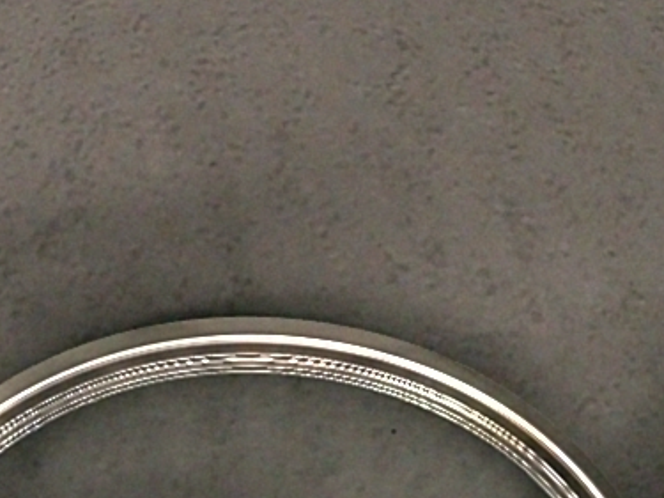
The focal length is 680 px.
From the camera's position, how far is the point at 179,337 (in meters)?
0.120

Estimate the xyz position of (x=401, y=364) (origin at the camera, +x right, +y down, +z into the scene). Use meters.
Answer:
(0.013, 0.021, 0.124)

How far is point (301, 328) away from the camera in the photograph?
124 millimetres

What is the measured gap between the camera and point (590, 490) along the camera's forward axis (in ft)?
0.390

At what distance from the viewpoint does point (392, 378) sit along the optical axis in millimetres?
126

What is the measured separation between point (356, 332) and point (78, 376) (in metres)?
0.052

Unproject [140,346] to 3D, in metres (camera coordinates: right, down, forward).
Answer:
(-0.034, 0.017, 0.119)

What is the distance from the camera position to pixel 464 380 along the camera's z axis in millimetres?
124

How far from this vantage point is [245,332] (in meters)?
0.122

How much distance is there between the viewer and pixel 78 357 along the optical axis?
11.6cm

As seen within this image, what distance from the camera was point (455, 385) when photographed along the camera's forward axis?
0.406 feet

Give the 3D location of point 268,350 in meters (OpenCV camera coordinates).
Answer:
(-0.012, 0.018, 0.124)

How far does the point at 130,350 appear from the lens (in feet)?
0.387
